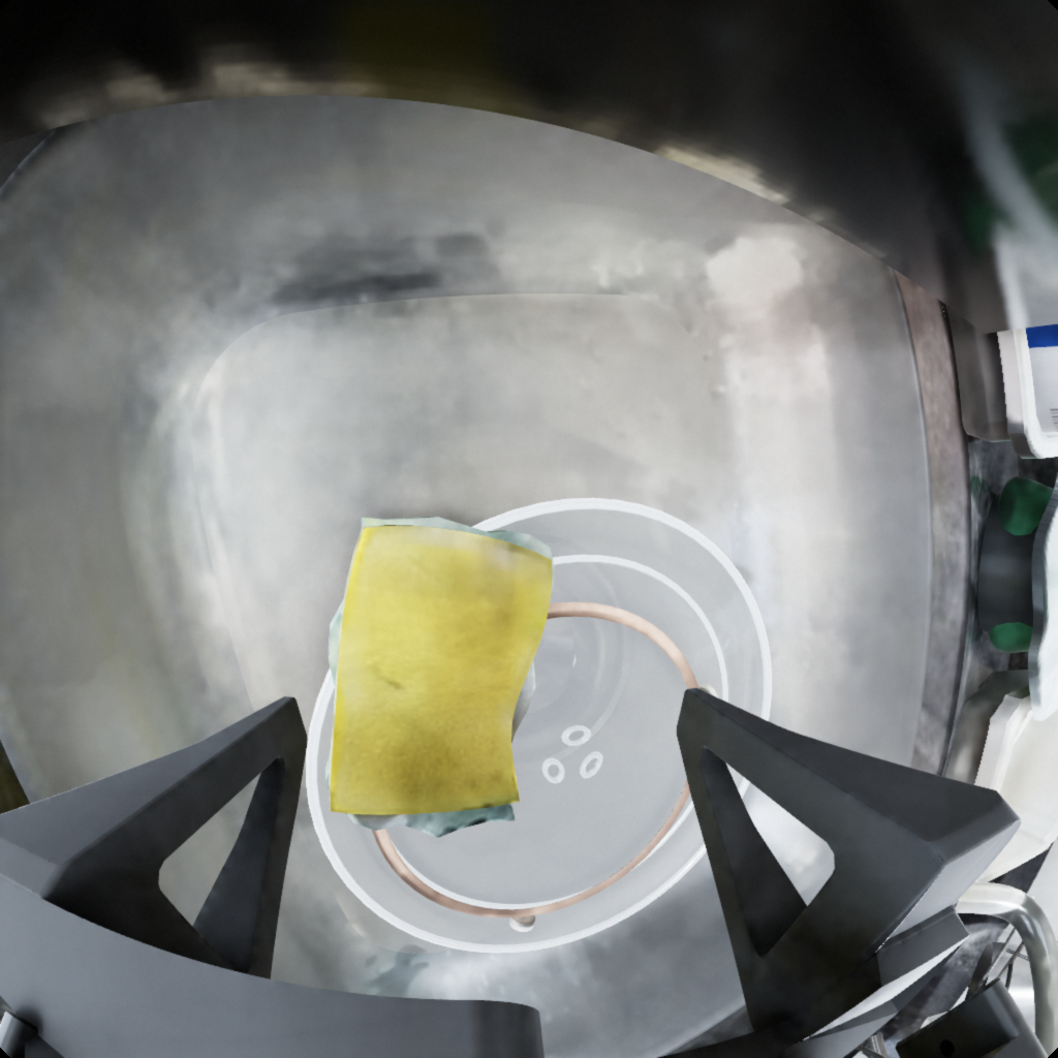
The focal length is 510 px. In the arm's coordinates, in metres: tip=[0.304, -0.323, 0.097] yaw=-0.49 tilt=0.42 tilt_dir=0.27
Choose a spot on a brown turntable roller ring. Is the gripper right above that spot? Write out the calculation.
Brown turntable roller ring: at (522, 924)
Where the gripper would land: (437, 653)
Offset right in the image ~ 0.037 m
Offset up in the image ~ -0.164 m
Image right, in the arm's axes = (cos(yaw), sin(yaw)) = (cos(-0.49), sin(-0.49)) = (0.882, -0.471)
Image up, in the arm's axes = (-sin(yaw), cos(yaw)) = (0.471, 0.882)
Move = offset right * image right + offset up * image up = 0.037 * (0.882, -0.471) + (-0.164) * (0.471, 0.882) = (-0.045, -0.162) m
New position = tip + move = (0.304, -0.323) + (-0.045, -0.162) = (0.259, -0.485) m
Distance to move = sqrt((-0.045)**2 + (-0.162)**2) = 0.168 m
Lined up (within 0.02 m)? 0.168 >= 0.02, so no
